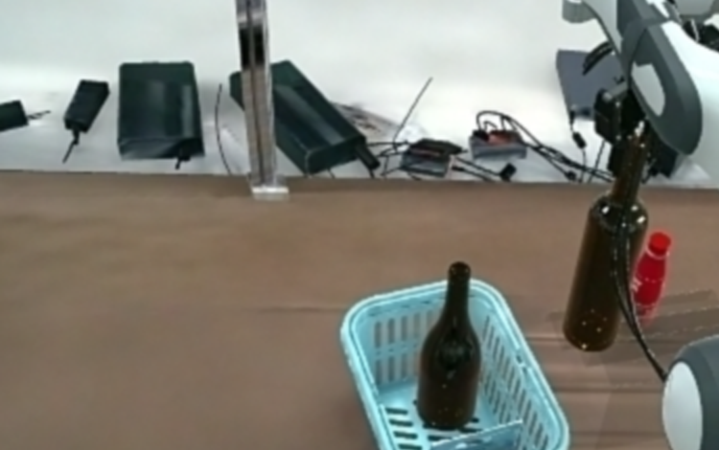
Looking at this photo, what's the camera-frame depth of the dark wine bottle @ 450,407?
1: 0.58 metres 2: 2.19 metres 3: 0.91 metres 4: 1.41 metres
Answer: 4
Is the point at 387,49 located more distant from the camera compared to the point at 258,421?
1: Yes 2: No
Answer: 1
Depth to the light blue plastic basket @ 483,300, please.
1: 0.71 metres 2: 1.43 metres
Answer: 2
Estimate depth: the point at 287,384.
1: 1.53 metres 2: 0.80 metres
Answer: 1
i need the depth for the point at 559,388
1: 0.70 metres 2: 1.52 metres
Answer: 2
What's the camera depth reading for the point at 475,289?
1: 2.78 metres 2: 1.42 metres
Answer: 2
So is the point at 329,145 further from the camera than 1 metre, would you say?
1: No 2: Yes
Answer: 2
